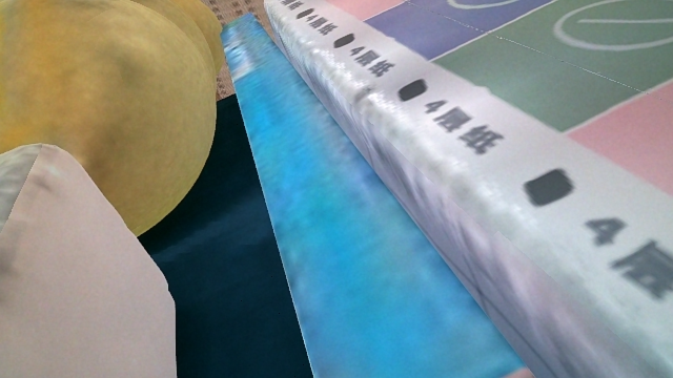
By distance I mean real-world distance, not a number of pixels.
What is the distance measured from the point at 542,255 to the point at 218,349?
4.19 inches

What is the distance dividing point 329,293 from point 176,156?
0.13 m

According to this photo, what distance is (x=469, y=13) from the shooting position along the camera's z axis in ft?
0.50

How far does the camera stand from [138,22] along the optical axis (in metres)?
0.19

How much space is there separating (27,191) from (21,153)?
0.02 m

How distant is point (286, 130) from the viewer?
151mm

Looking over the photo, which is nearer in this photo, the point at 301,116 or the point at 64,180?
the point at 64,180

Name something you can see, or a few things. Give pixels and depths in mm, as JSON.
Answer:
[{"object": "blue flat package", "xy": [410, 297], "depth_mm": 81}]

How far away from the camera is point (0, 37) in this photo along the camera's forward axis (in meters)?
0.17

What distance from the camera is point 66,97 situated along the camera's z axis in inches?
6.54

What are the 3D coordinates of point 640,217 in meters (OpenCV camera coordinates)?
(0.039, 0.004, 0.070)

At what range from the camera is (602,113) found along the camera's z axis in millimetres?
91

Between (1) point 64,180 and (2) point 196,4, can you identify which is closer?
(1) point 64,180

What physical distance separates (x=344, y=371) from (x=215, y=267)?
116 millimetres

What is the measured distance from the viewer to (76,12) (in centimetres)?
17.6

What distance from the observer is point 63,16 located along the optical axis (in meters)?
0.17

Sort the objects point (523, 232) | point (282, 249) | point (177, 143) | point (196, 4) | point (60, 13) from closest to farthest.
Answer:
1. point (523, 232)
2. point (282, 249)
3. point (60, 13)
4. point (177, 143)
5. point (196, 4)

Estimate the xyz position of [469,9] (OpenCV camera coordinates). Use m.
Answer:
(0.038, -0.051, 0.154)
